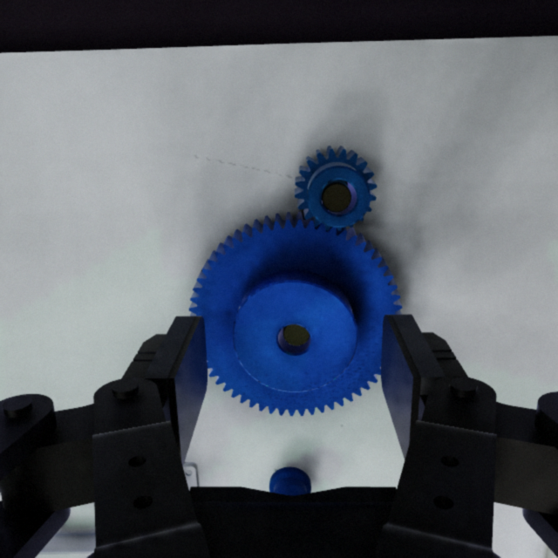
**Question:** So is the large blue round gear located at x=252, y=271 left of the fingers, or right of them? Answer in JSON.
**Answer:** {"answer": "left"}

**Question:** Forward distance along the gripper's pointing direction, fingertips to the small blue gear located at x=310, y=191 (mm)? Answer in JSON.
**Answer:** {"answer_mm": 8}

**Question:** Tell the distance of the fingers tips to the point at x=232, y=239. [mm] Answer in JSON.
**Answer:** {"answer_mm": 36}

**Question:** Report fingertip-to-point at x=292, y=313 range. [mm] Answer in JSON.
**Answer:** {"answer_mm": 12}

